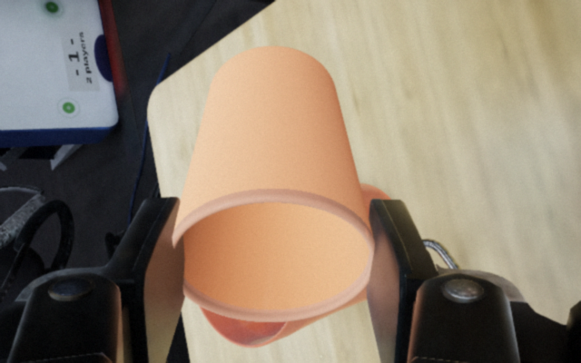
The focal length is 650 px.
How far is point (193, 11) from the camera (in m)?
1.684
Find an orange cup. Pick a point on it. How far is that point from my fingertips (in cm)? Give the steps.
Where the fingertips would meet: at (274, 239), depth ≈ 13.2 cm
Orange cup: at (305, 254), depth ≈ 14.7 cm
Forward = object depth − fingertip depth = 14.7 − 13.2 = 1.5 cm
Right of the fingertips ≈ 0.7 cm
Down from the fingertips ≈ 0.5 cm
Total distance = √(forward² + right² + down²) = √(1.5² + 0.7² + 0.5²) = 1.7 cm
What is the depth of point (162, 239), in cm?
10.9
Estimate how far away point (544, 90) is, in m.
0.259
